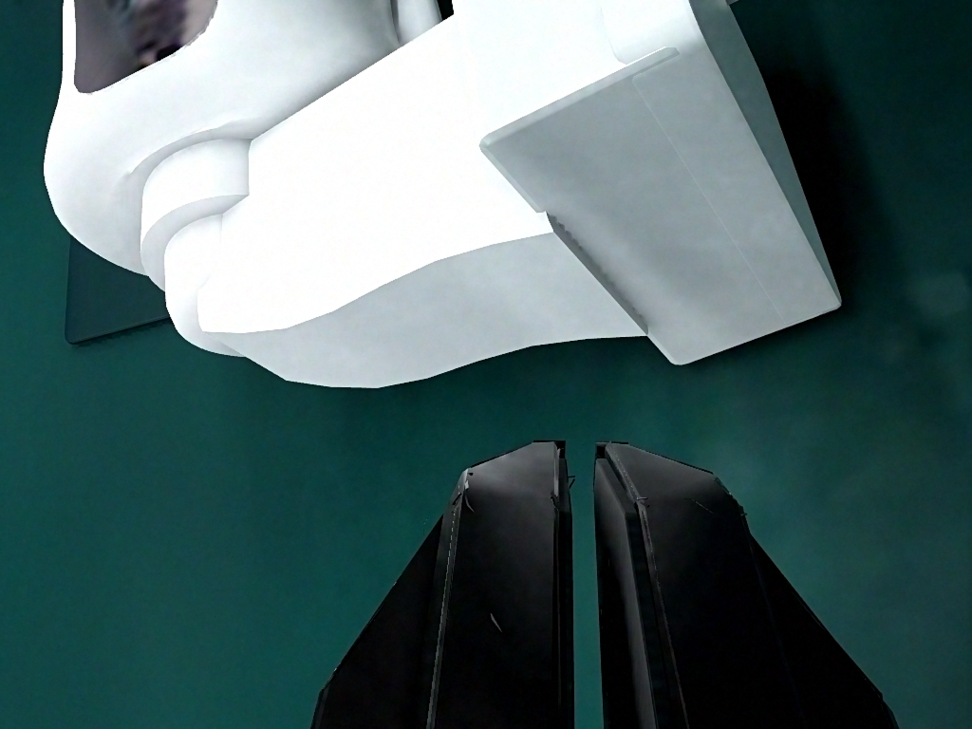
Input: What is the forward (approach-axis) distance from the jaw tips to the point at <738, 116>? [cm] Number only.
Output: 5.5
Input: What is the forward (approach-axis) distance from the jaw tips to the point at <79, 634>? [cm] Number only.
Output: 12.2
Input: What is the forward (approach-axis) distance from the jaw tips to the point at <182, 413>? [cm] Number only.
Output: 15.5
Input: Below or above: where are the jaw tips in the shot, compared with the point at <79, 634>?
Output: above
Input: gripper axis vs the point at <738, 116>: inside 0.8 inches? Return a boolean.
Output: false
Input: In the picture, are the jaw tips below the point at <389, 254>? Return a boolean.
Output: true
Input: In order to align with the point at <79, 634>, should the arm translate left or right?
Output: left
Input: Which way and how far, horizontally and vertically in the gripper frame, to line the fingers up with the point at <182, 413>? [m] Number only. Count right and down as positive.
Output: [-0.100, 0.085]
